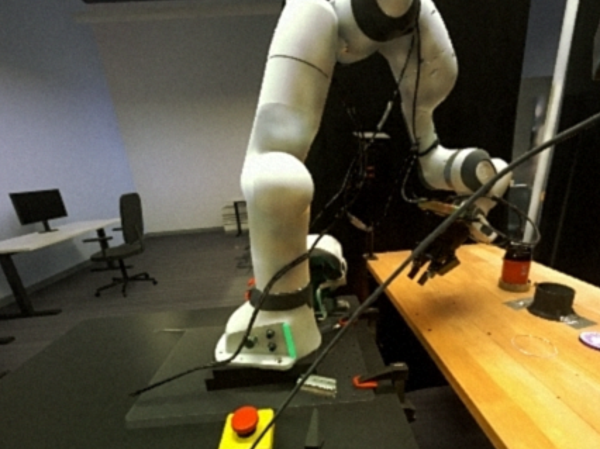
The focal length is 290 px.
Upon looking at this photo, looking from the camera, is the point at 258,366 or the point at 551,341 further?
the point at 551,341

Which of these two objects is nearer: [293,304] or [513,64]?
[293,304]

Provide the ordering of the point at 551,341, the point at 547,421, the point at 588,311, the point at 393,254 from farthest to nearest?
the point at 393,254, the point at 588,311, the point at 551,341, the point at 547,421

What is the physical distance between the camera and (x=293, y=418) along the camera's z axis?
47.2 centimetres

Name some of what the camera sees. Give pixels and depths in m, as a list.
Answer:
- black cup holder (542,306): 0.662 m
- dark jar (521,259): 0.780 m

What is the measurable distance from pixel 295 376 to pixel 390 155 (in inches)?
39.27

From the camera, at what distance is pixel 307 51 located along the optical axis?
0.479 meters

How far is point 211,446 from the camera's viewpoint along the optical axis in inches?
17.24

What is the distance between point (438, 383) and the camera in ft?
4.834

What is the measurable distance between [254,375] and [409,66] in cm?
65.7

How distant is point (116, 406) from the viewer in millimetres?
556

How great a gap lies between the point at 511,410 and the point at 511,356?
0.508 ft

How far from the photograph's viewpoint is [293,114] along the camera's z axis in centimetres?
49.0

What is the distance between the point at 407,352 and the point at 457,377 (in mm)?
1043

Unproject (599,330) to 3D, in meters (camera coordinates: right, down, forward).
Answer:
(0.690, 0.248, 0.585)

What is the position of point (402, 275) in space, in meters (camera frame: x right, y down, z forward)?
(0.379, 0.199, 1.013)

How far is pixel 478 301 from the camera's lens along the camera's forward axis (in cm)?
76.7

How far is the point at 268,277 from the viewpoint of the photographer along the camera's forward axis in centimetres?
53.0
